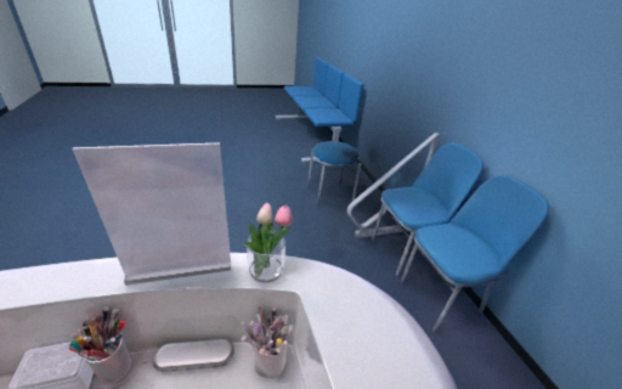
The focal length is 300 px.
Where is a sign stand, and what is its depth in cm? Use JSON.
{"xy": [131, 191], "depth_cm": 51.3}
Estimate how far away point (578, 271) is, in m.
1.289
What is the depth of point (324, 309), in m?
0.608
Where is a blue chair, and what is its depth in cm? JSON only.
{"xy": [476, 249], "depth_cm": 157.3}
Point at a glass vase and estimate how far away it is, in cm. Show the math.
Position in the image: (258, 264)
Endpoints: (247, 264), (285, 258)
Apparent size = √((285 − 247)² + (264 − 258)²) = 38 px
Actual size ≈ 7.8 cm
Depth = focal length × actual size ÷ apparent size = 300 × 7.8 ÷ 38 = 61.6 cm
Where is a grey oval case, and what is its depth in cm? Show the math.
Position in the image: (197, 359)
Endpoints: (153, 358), (234, 351)
Apparent size = √((234 − 153)² + (358 − 351)²) = 81 px
Actual size ≈ 17.5 cm
Depth = focal length × actual size ÷ apparent size = 300 × 17.5 ÷ 81 = 64.8 cm
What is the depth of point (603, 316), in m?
1.217
